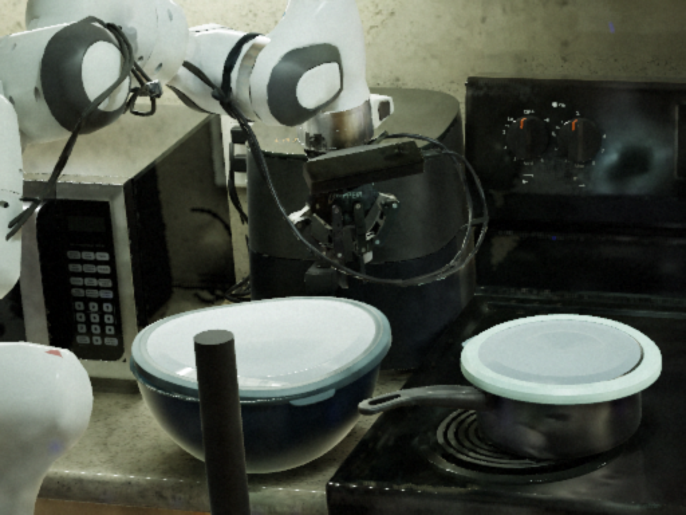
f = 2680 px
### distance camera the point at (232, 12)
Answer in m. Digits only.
3.53

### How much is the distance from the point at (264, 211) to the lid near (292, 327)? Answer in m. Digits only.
0.24

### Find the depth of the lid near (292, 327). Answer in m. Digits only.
3.10

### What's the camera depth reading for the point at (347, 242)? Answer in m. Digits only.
3.26

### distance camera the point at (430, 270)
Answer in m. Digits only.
3.28

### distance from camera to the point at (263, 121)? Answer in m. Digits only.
2.95

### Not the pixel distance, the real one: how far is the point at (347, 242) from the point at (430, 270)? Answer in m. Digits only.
0.11

